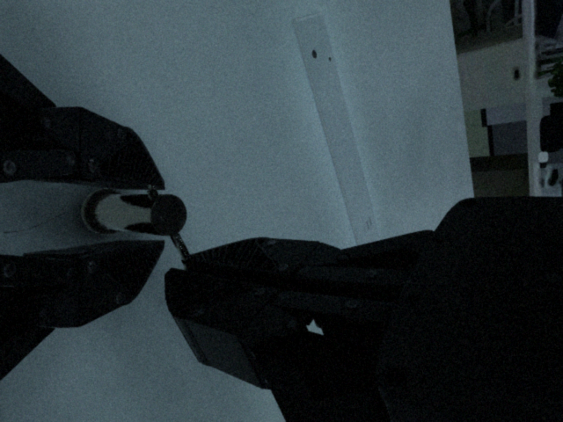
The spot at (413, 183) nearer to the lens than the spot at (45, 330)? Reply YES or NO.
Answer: NO
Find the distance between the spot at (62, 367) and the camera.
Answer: 18.8 cm
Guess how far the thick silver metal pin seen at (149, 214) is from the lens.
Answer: 15.6 cm
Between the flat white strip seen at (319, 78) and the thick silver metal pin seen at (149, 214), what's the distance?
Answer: 27.4 cm
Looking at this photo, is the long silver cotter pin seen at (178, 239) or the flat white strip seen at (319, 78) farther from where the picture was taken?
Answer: The flat white strip
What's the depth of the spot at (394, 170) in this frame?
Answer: 53.5 cm
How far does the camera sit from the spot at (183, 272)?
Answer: 16.4 cm
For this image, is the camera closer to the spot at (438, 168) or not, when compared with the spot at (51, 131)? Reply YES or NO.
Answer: NO
